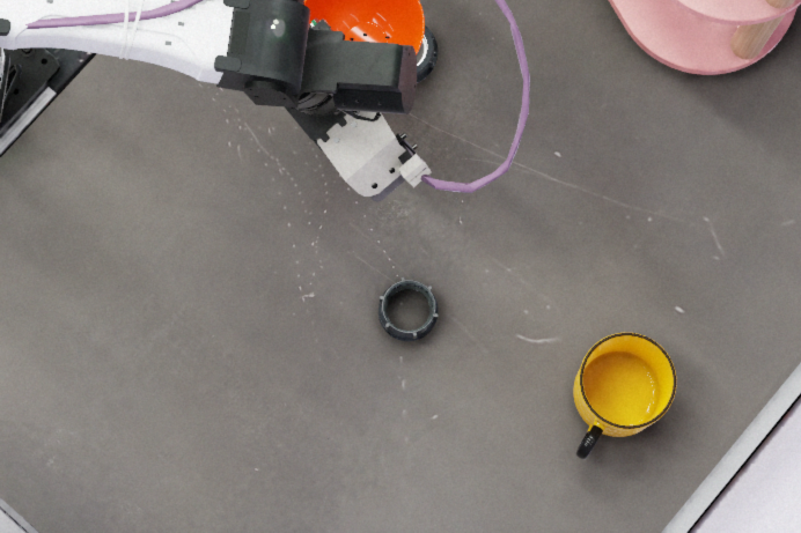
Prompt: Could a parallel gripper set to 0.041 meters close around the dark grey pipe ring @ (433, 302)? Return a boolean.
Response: false

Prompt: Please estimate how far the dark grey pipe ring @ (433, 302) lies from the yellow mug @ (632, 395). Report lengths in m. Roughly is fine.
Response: 0.2 meters

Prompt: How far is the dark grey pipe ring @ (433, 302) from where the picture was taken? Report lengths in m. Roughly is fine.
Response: 2.2 meters

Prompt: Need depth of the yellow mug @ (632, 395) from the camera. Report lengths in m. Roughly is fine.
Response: 2.2 meters

